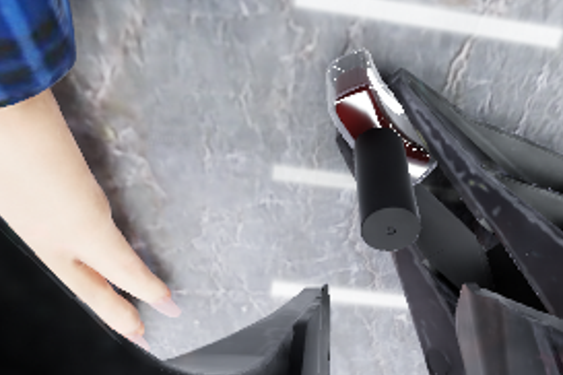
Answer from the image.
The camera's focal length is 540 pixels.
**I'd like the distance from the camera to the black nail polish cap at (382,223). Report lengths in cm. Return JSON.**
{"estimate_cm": 13.1}

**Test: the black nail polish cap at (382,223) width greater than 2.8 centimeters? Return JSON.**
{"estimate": false}

